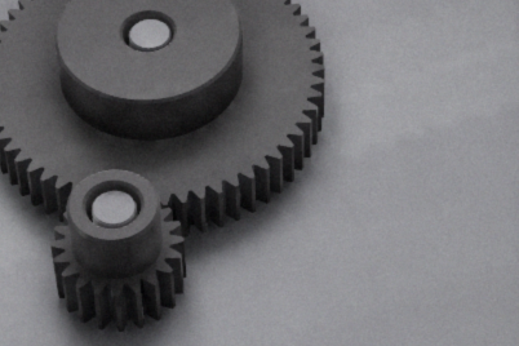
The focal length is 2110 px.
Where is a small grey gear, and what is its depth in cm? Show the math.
Position in the image: (136, 258)
Edge pixels: (106, 170), (129, 320)
Apparent size = √((129 - 106)² + (320 - 170)²) = 152 px
Actual size ≈ 2.6 cm
Depth = focal length · actual size / apparent size = 2110 · 2.6 / 152 = 36.1 cm
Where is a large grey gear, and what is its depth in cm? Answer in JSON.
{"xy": [92, 94], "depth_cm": 37.0}
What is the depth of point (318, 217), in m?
0.37
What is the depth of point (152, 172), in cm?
36.9
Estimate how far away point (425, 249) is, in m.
0.37
